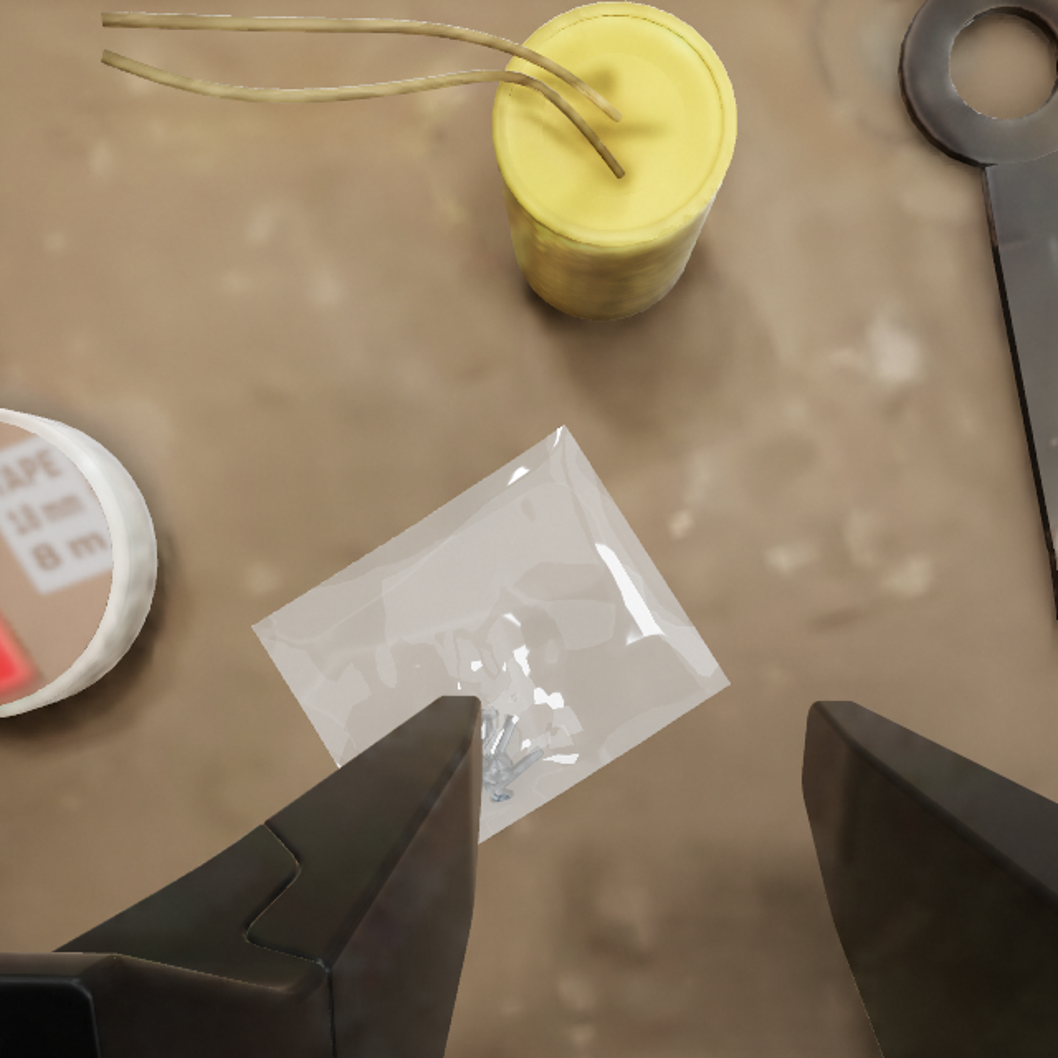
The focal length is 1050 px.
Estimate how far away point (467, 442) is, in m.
0.208
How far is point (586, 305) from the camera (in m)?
0.194
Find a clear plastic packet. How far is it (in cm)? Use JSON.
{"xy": [463, 612], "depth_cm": 20.4}
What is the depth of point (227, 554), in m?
0.210
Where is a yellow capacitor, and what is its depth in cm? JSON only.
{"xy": [635, 185], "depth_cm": 15.3}
